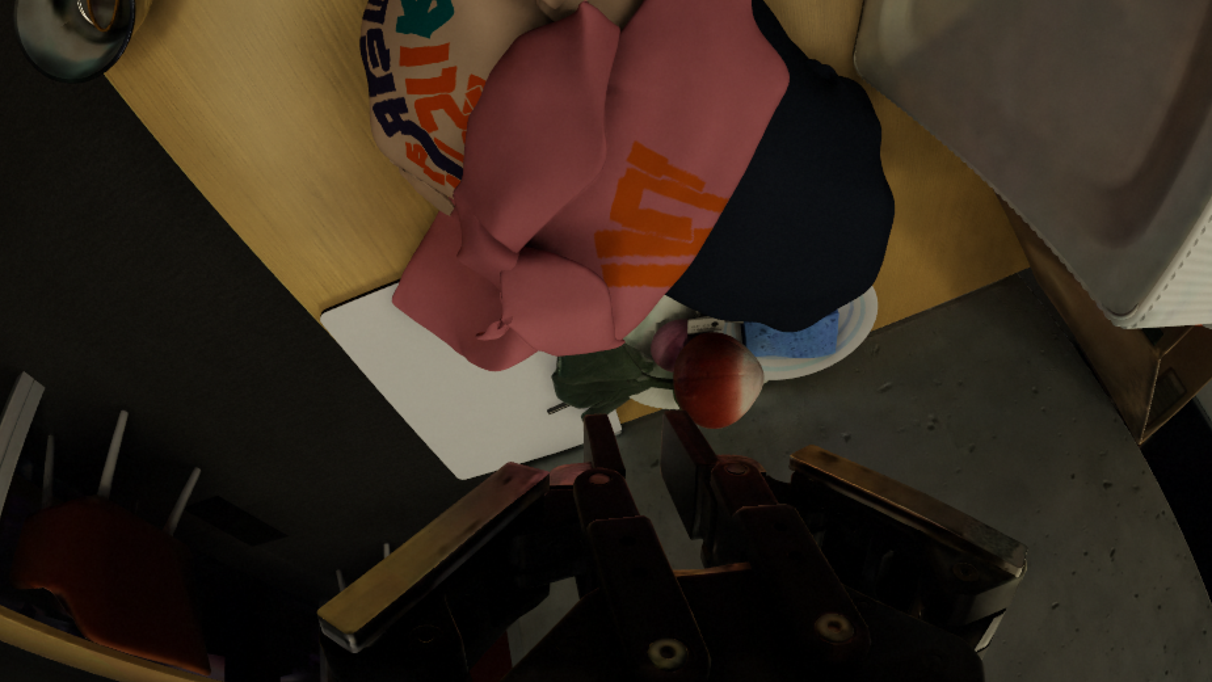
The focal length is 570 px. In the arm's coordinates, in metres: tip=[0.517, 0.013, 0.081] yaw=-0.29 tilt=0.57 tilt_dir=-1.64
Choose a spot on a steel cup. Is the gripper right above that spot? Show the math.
Steel cup: pixel (58, 25)
Where the gripper would land: (563, 221)
Gap right in the image: about -0.266 m
Gap up in the image: about 0.127 m
Image right, in the arm's axes = (cos(yaw), sin(yaw)) = (cos(-0.29), sin(-0.29)) = (0.958, -0.286)
Image up, in the arm's axes = (-sin(yaw), cos(yaw)) = (0.286, 0.958)
Move = gap right * image right + gap up * image up = -0.266 * (0.958, -0.286) + 0.127 * (0.286, 0.958) = (-0.219, 0.198) m
Goal = tip + move = (0.517, 0.013) + (-0.219, 0.198) = (0.298, 0.211) m
Distance to move = sqrt((-0.219)^2 + 0.198^2) = 0.295 m
Lined up (within 0.02 m)? 0.295 >= 0.02, so no
